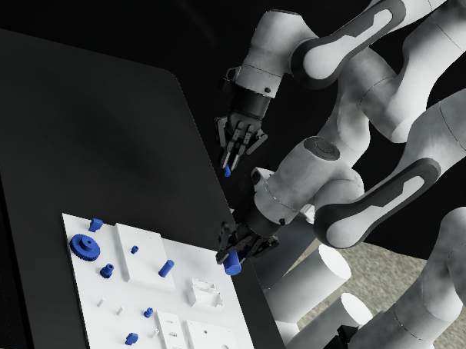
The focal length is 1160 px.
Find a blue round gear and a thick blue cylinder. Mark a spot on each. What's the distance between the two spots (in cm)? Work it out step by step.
Blue round gear: pixel (84, 246), depth ≈ 221.5 cm
Thick blue cylinder: pixel (233, 260), depth ≈ 233.9 cm
Difference in the image plane ≈ 29.1 cm
Depth difference = 233.9 - 221.5 = 12.4 cm
Distance = sqrt(difference in the image plane^2 + depth difference^2) = sqrt(29.1^2 + 12.4^2) = 31.6 cm
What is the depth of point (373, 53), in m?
2.616
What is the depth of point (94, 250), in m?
2.235
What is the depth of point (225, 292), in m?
2.380
